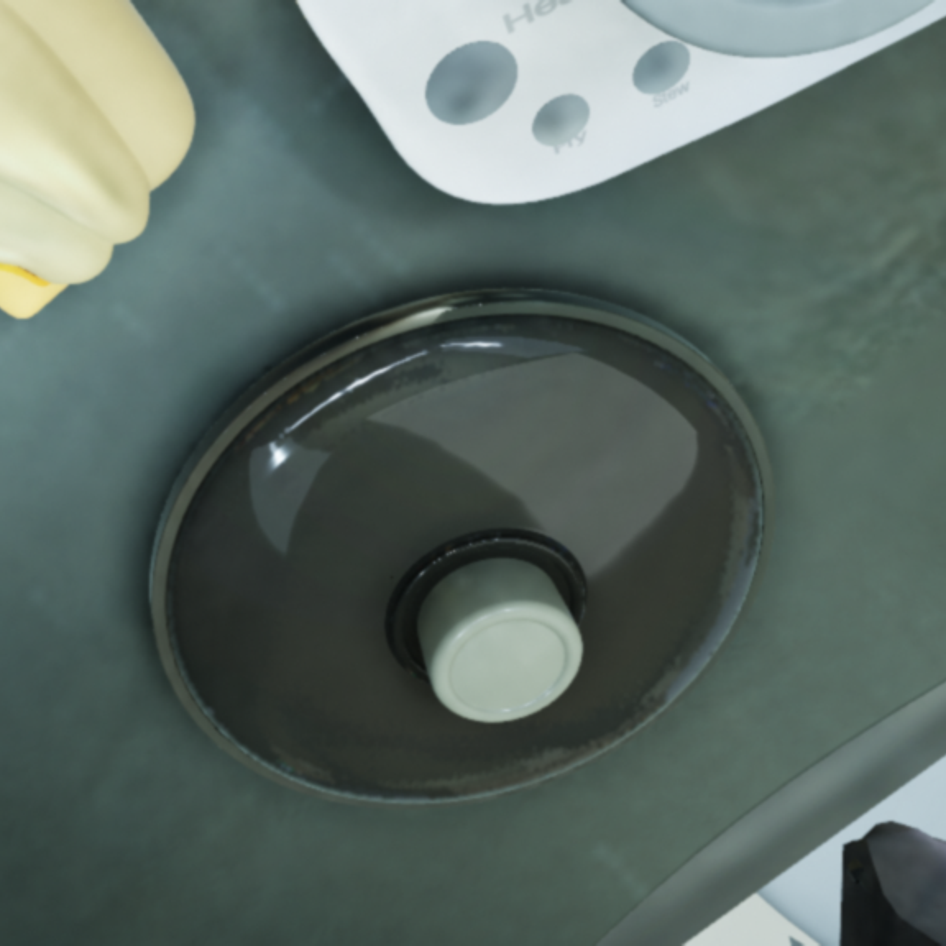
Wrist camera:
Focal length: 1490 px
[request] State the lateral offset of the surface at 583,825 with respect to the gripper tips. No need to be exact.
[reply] 5 centimeters to the right
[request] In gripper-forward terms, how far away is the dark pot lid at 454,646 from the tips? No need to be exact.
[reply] ~11 centimeters
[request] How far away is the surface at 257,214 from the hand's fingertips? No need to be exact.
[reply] ~14 centimeters
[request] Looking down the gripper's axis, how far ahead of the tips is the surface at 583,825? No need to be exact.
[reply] ~15 centimeters
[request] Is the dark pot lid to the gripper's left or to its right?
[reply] Right
